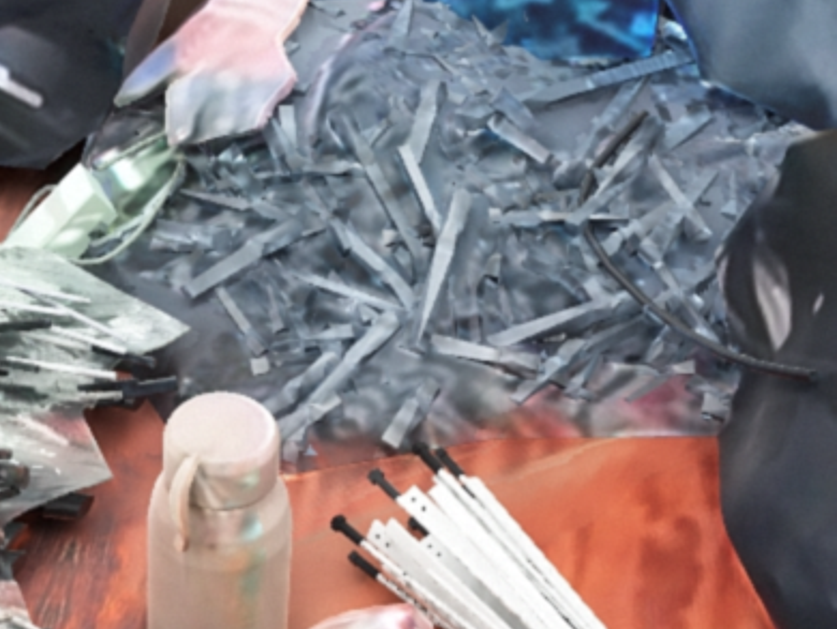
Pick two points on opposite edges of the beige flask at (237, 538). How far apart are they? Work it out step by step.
True size ~ 6.9 cm
Endpoints: (148, 538), (291, 538)
Size in pixels = 291 - 148 = 143 px
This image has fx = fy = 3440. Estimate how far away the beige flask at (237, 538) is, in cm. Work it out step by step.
Distance from the camera = focal length * true size / size in pixels = 3440 * 6.9 / 143 = 166.0 cm
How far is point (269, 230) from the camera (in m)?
1.90
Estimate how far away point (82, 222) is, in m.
1.92
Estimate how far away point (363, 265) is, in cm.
189.9
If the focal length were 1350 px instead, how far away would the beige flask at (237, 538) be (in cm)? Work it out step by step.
Distance from the camera = focal length * true size / size in pixels = 1350 * 6.9 / 143 = 65.1 cm
